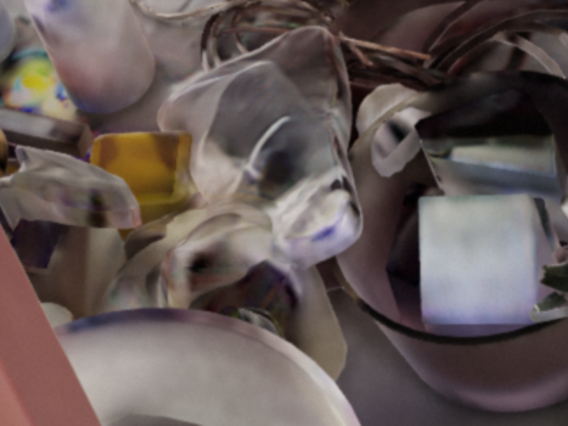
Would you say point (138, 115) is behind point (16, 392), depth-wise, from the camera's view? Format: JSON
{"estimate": true}
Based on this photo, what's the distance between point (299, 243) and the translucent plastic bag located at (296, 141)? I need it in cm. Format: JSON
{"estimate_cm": 9}
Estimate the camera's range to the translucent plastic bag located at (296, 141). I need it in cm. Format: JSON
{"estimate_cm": 304}
